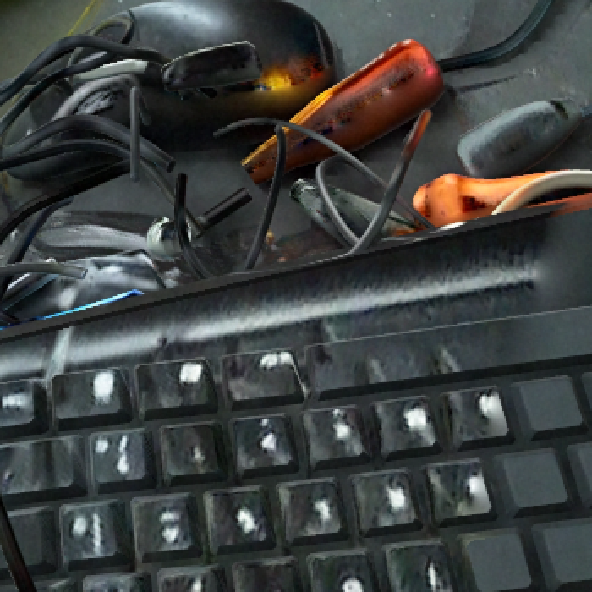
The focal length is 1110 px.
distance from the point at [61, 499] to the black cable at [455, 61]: 22cm
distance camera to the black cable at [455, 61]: 42cm
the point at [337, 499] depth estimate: 30cm
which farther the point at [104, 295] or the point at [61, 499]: the point at [104, 295]
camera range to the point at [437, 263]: 33cm
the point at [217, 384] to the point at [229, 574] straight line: 5cm
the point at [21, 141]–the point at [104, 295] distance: 7cm
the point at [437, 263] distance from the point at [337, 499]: 8cm
